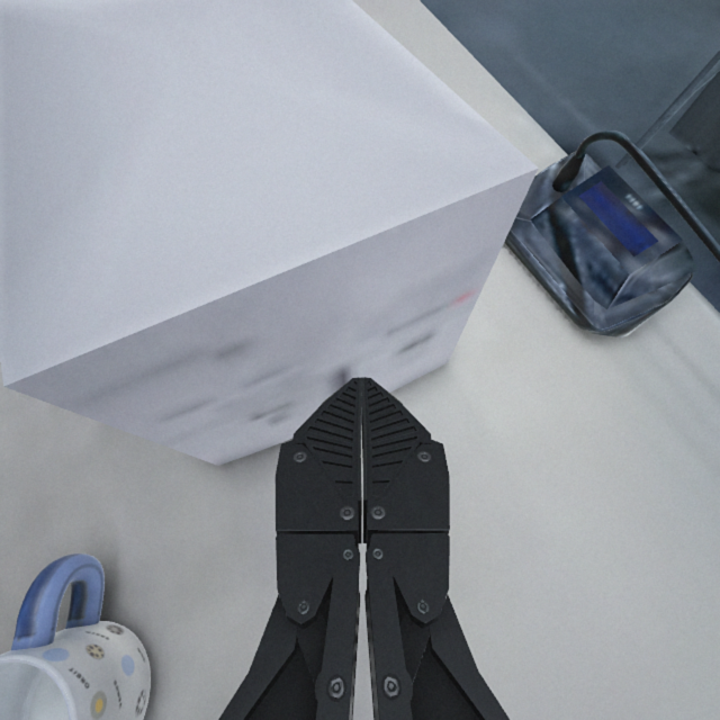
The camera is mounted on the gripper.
quick check: point [359, 203] or point [599, 138] closer to cam? point [359, 203]
quick check: point [367, 299] or point [57, 393] closer to cam? point [57, 393]
quick check: point [72, 33] or point [570, 308] closer to cam? point [72, 33]
So how far away from us is point [412, 90] in this picture, in mm? 181
how far between point [72, 33] and point [359, 203]
(Unit: mm) 216
Point [599, 138] is how far from point [367, 299], in mm? 345
